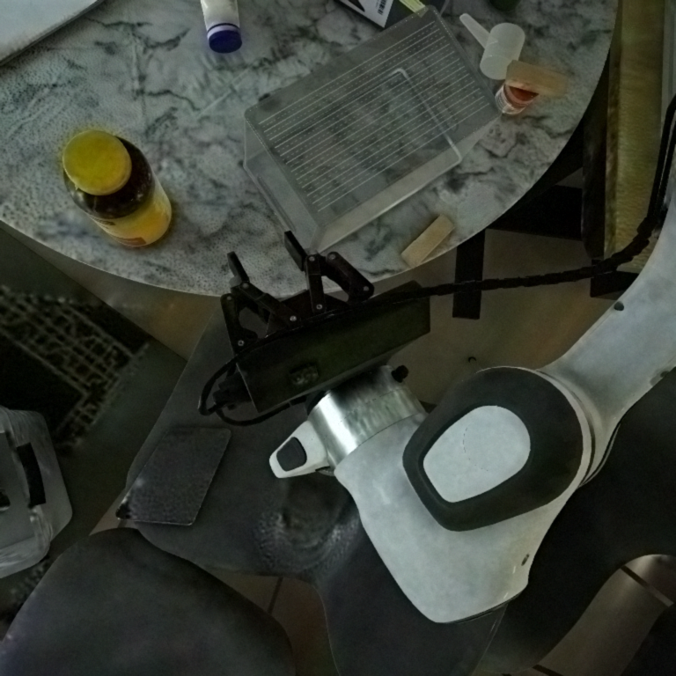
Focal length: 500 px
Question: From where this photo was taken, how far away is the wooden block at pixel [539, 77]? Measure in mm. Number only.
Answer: 617

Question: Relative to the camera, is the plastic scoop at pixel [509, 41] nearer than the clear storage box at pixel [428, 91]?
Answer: No

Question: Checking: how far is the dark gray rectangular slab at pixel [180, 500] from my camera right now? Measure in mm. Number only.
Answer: 836

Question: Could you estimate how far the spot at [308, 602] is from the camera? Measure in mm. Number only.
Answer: 1324

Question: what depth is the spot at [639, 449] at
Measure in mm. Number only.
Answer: 876

